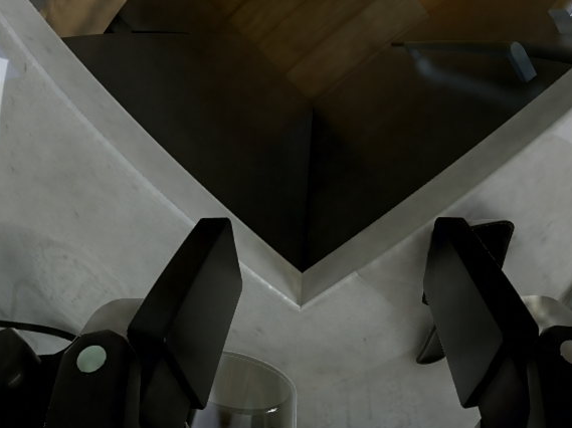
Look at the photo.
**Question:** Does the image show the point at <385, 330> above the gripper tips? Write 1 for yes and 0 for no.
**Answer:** 0

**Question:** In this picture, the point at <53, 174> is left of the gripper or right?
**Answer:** Left

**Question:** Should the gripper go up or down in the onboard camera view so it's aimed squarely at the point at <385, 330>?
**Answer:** Down

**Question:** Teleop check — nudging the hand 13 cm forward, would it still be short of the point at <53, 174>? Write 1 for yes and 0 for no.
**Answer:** 0

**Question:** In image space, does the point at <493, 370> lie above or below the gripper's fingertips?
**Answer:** Below

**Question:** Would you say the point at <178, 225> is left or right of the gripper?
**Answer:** Left

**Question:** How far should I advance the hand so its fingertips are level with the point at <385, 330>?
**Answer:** 7.7 cm

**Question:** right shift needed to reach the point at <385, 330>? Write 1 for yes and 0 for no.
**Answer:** 1

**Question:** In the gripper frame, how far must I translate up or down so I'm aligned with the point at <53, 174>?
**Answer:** 0.1 cm up

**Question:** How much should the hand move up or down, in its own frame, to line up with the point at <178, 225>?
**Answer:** 3.4 cm down

